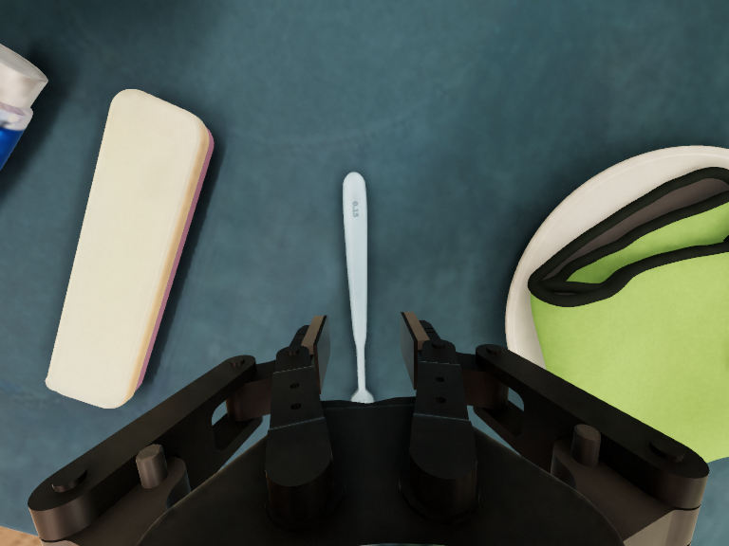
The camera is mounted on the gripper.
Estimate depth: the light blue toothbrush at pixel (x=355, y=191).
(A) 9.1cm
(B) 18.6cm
B
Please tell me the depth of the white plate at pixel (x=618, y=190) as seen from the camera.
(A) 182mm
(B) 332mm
A
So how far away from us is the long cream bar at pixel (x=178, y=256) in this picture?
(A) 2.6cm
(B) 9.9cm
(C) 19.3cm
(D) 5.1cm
C
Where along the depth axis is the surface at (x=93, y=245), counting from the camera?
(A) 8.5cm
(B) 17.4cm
B
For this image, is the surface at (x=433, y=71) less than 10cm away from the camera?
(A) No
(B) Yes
A
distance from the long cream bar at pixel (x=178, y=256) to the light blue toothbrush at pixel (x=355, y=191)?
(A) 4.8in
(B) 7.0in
A
